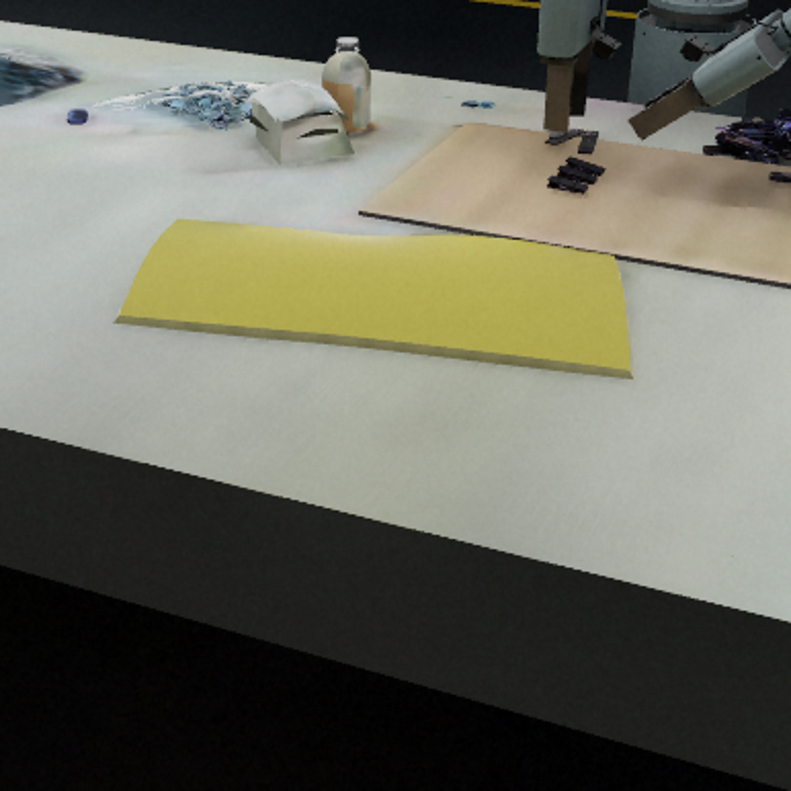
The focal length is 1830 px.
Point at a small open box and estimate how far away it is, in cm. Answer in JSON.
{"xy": [292, 117], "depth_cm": 232.4}
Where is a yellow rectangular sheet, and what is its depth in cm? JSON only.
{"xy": [232, 277], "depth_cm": 195.0}
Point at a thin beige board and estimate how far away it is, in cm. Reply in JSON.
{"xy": [650, 228], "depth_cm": 209.0}
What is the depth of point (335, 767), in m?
2.431
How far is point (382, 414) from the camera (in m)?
1.695
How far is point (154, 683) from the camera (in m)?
2.609
